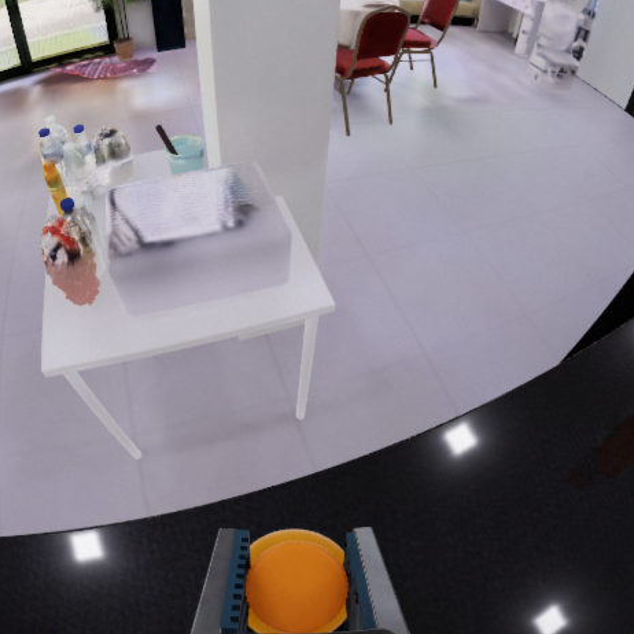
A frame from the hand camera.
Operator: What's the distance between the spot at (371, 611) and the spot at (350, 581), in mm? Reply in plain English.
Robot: About 16 millimeters.
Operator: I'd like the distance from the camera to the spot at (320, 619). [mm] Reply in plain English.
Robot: Estimated at 102 millimeters.
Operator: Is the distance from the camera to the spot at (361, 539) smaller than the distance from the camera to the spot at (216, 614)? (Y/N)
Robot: N
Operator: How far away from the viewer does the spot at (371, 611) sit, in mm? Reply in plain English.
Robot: The spot at (371, 611) sits about 91 millimeters away.
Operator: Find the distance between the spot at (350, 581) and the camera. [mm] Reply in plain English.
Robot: The depth is 106 millimeters.
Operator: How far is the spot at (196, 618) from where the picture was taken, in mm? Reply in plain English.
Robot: Somewhere near 85 millimeters.
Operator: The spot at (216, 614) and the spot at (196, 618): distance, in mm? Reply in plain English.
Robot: I get 5 millimeters.
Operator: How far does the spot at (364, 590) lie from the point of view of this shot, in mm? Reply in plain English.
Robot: I'd say 98 millimeters.
